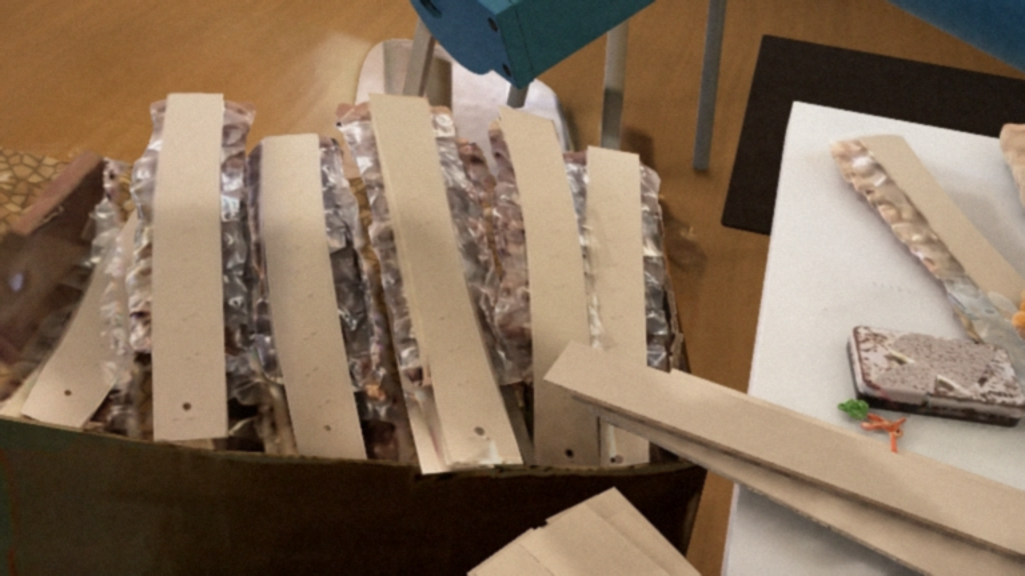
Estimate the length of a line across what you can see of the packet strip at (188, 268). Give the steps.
Actual size ≈ 7.7 cm
Opposite edges: (129, 268), (252, 268)
Size in pixels = 252 - 129 = 123 px
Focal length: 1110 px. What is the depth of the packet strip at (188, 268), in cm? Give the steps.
Depth = focal length * actual size / size in pixels = 1110 * 7.7 / 123 = 69.5 cm
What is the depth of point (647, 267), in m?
0.783
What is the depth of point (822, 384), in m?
0.669
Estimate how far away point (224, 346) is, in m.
0.667
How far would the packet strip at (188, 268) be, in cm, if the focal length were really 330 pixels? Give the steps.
Depth = focal length * actual size / size in pixels = 330 * 7.7 / 123 = 20.7 cm
